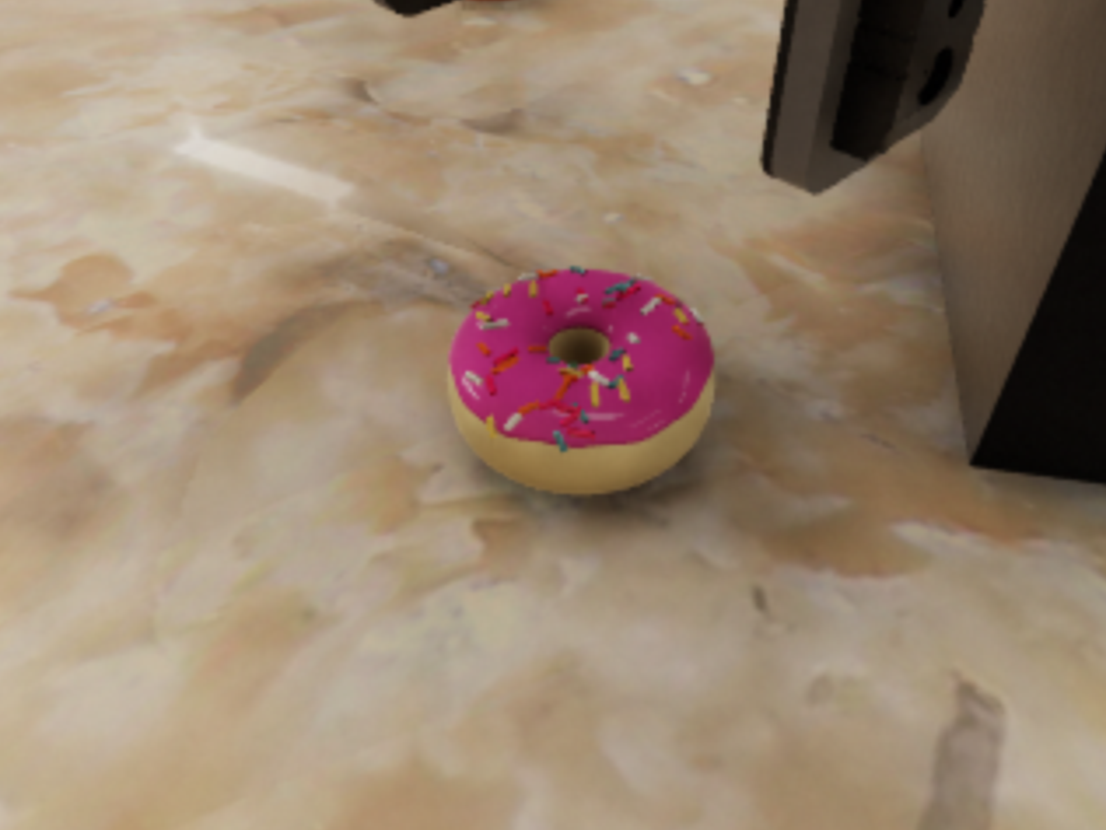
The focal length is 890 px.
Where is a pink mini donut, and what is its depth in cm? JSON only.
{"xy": [628, 404], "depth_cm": 16.4}
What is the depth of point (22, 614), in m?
0.166
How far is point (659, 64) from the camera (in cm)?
32.2
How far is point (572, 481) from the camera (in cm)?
16.8
